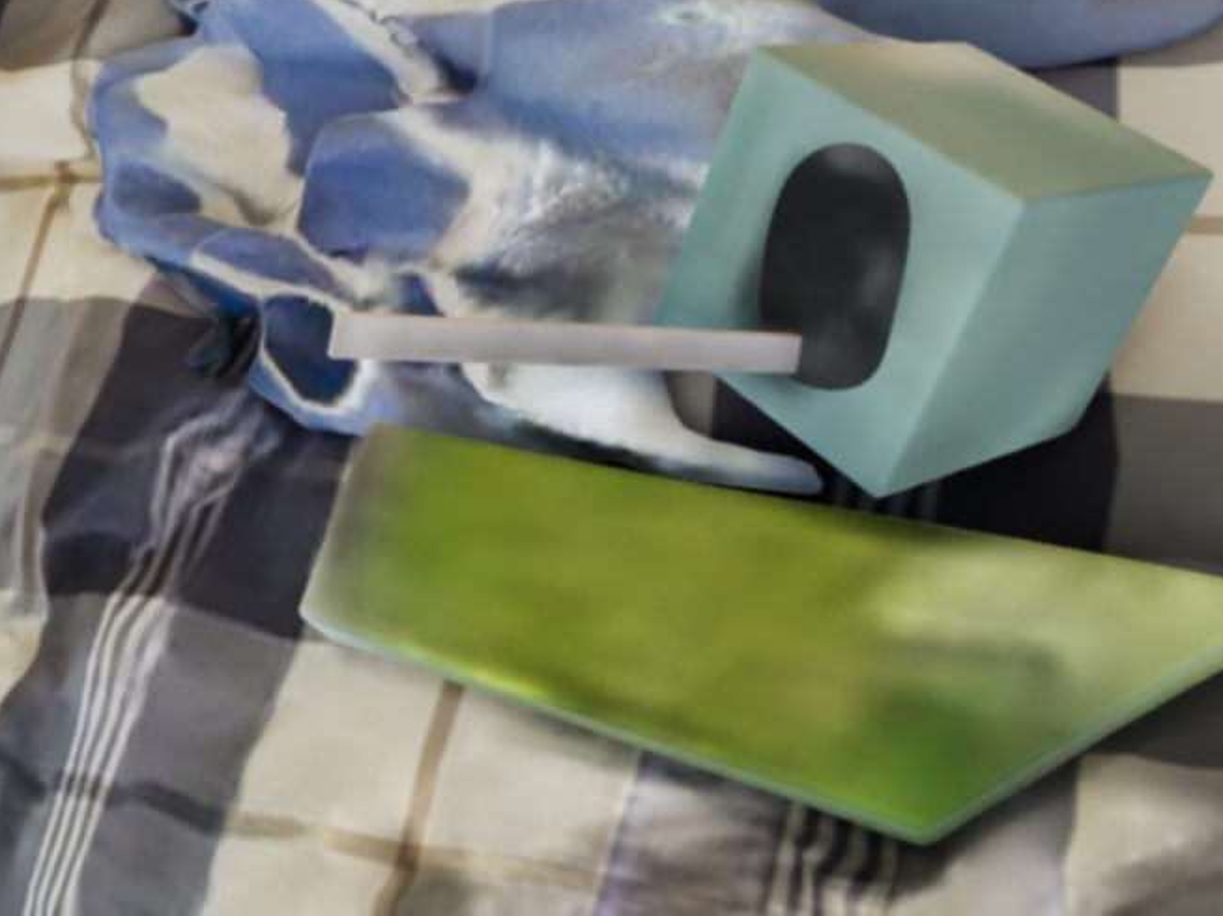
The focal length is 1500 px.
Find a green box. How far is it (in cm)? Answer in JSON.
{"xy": [829, 621], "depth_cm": 51.4}
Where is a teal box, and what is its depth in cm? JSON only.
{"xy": [876, 305], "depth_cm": 47.3}
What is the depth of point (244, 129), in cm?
75.8
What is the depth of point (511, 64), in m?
0.623
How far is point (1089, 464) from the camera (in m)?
0.554
